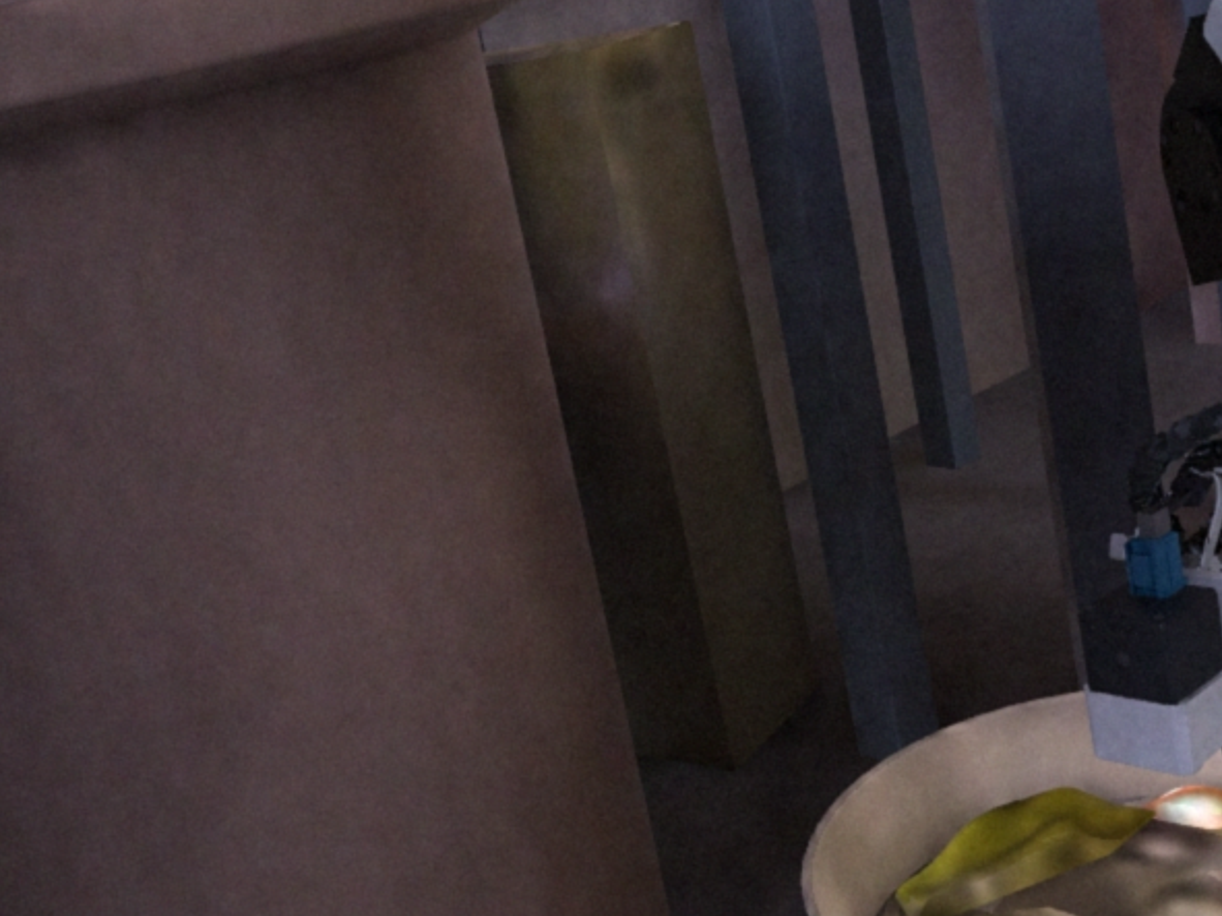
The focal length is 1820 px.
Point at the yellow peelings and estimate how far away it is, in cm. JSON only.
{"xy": [976, 869], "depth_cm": 62.8}
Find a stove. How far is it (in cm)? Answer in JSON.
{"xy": [304, 900], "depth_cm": 60.9}
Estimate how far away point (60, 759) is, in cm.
58.8
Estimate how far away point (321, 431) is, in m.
0.590
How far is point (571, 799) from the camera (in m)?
0.678
